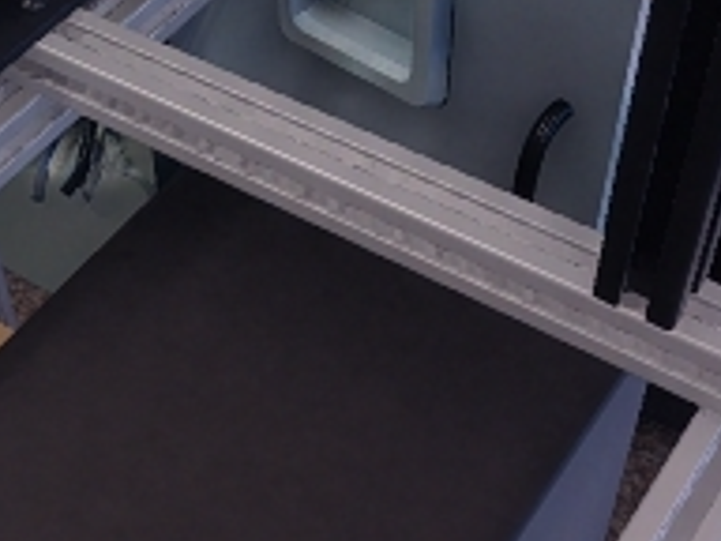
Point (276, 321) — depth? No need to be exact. I'd estimate 42 cm.
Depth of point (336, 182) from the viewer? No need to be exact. It's about 35 cm away.
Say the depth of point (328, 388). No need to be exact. The camera is 40 cm from point (328, 388).
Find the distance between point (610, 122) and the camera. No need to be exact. Approximately 71 cm.
